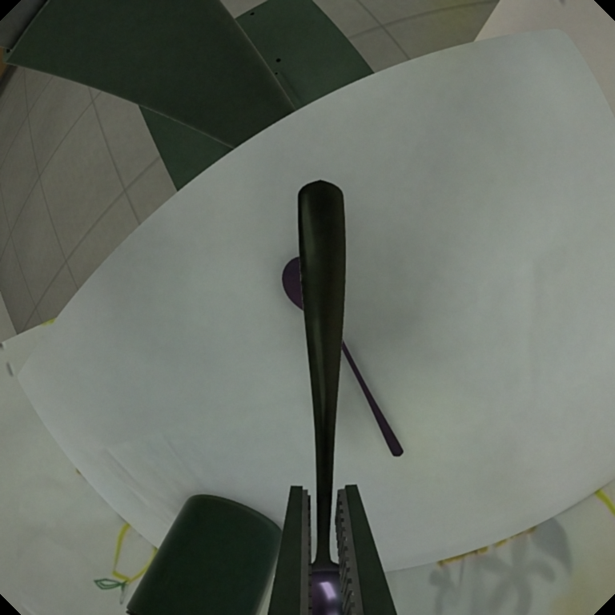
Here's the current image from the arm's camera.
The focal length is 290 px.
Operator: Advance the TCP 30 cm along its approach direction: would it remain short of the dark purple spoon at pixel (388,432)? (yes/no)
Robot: no
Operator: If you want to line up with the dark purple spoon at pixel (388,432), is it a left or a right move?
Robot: right
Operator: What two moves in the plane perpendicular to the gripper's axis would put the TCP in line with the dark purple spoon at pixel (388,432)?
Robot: right: 6.5 cm and down: 5.3 cm
